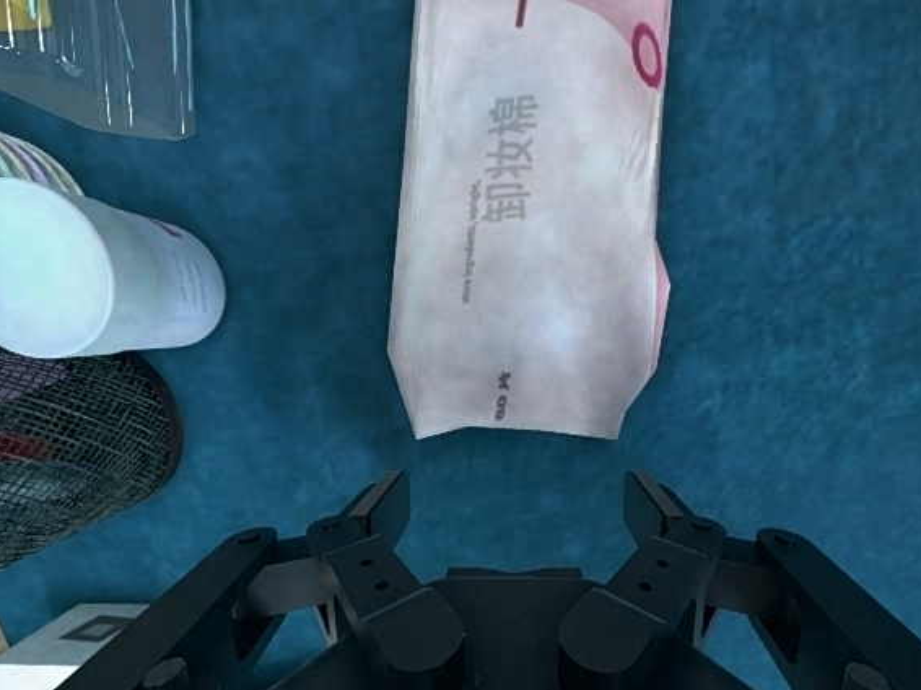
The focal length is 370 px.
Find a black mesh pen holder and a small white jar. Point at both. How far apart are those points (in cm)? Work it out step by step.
Black mesh pen holder: at (119, 445), depth ≈ 14.1 cm
Small white jar: at (205, 290), depth ≈ 14.5 cm
Gap across the image ≈ 6.7 cm
Depth gap = 14.5 − 14.1 = 0.4 cm
Distance = √(gap across the image² + depth gap²) = √(6.7² + 0.4²) = 6.7 cm
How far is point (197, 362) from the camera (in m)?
0.163
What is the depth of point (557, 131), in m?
0.116
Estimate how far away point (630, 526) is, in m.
0.137
